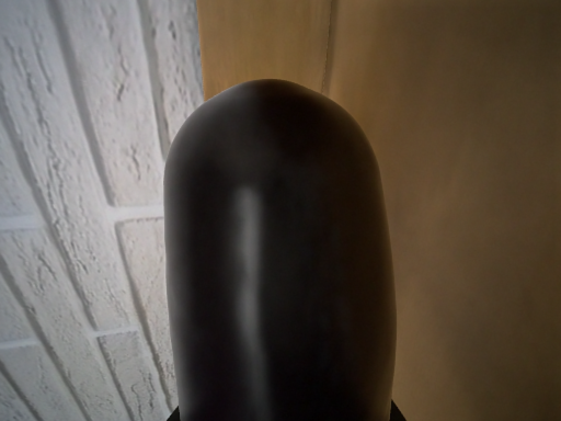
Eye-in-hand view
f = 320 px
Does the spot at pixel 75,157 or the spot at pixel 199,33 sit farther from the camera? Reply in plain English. The spot at pixel 75,157 is farther.
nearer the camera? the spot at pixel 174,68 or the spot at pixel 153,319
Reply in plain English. Should be the spot at pixel 174,68.
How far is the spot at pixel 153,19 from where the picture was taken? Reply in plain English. I'd say 18.7 cm.
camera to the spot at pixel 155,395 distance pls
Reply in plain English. About 38.1 cm from the camera.
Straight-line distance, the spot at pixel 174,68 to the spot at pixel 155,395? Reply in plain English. They're about 37.1 cm apart.
